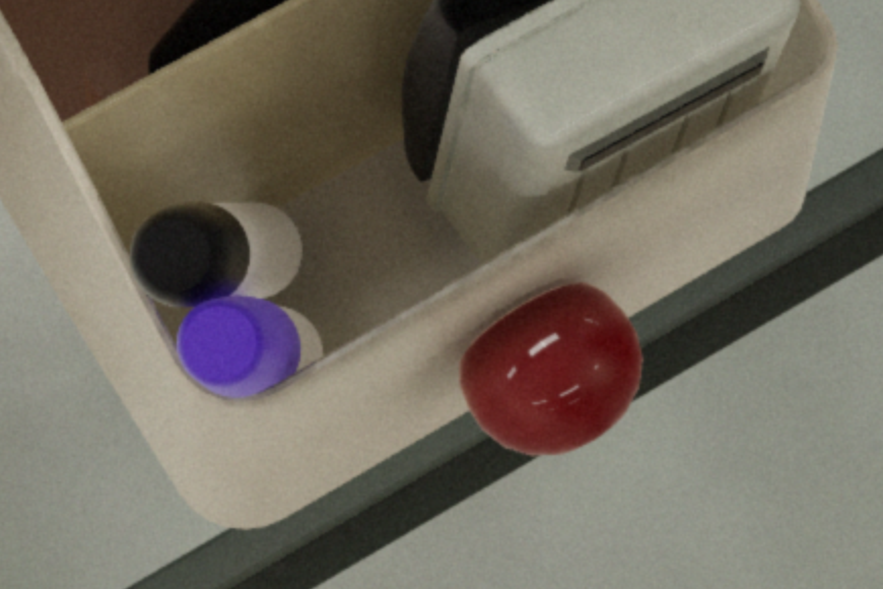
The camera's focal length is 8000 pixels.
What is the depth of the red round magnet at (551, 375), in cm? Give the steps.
Actual size ≈ 3.0 cm
Edge pixels: (479, 424), (631, 322)
Size in the image = √((631 - 479)² + (424 - 322)²) = 183 px
Depth = focal length · actual size / size in the image = 8000 · 3.0 / 183 = 131.1 cm
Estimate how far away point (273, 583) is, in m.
1.875
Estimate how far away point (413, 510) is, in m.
1.884
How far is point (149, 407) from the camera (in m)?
1.348
